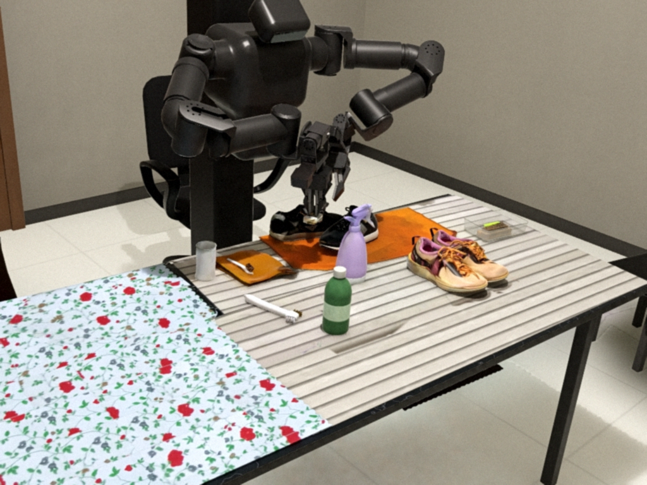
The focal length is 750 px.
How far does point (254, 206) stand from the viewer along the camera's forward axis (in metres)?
3.30

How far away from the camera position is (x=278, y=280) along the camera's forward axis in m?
1.98

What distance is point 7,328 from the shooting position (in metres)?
1.68

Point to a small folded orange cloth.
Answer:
(268,269)

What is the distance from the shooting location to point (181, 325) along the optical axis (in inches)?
68.41

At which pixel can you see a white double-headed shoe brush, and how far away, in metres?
[249, 299], 1.849 metres

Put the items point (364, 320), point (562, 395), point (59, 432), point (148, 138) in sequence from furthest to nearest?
point (148, 138), point (562, 395), point (364, 320), point (59, 432)

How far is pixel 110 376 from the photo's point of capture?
1.54 meters

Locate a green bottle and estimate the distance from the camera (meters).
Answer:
(333,309), 1.715 meters

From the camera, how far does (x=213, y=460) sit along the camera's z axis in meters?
1.33

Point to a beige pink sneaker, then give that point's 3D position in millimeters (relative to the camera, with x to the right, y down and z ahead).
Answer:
[462, 276], at (364, 90, 1956)

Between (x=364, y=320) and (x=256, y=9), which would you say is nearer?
(x=364, y=320)

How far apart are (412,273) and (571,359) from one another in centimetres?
58.7

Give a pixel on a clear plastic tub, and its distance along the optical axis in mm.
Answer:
(469, 222), 2324 mm

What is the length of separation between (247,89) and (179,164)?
1481 mm

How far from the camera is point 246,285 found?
1936mm

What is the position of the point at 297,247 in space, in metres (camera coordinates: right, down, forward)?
(-0.076, 0.016, 2.166)

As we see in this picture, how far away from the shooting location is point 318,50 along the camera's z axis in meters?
2.15

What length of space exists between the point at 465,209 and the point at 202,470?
1497mm

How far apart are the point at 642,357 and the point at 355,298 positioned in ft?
5.53

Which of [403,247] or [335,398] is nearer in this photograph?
[335,398]

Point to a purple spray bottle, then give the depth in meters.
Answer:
(353,245), 1.946 meters

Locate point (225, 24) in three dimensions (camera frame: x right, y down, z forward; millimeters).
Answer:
(-274, -611, 2092)
